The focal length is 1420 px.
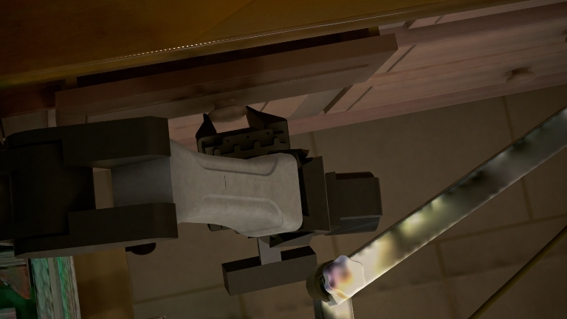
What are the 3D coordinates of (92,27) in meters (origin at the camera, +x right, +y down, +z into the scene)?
(-0.170, -0.117, 1.258)

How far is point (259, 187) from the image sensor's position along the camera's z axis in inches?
44.75

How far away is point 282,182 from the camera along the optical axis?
1.168 metres

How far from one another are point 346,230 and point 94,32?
29.2 cm

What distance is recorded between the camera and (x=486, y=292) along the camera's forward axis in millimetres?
2208

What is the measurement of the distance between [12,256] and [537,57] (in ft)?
2.895

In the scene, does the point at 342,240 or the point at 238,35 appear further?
the point at 342,240

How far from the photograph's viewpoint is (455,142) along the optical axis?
2234 mm

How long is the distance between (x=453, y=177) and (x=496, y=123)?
0.114m

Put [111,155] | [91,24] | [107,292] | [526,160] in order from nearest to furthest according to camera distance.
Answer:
[526,160] → [111,155] → [91,24] → [107,292]

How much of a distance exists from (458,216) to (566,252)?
4.825ft

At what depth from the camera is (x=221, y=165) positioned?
1.101 meters

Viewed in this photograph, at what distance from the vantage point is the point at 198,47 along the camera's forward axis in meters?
1.273

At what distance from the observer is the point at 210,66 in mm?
1376

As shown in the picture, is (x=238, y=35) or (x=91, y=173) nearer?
(x=91, y=173)

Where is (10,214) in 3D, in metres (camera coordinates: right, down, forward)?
(-0.205, 0.041, 1.066)

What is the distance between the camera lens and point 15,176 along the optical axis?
1.040 m

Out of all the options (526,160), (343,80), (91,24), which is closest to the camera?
(526,160)

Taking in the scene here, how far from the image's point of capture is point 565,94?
227.7 centimetres

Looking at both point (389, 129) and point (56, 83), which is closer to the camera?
point (56, 83)

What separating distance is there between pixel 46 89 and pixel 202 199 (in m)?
0.487

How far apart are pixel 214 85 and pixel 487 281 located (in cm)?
95.1

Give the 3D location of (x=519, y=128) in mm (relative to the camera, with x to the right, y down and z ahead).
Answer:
(376, -49, 2255)
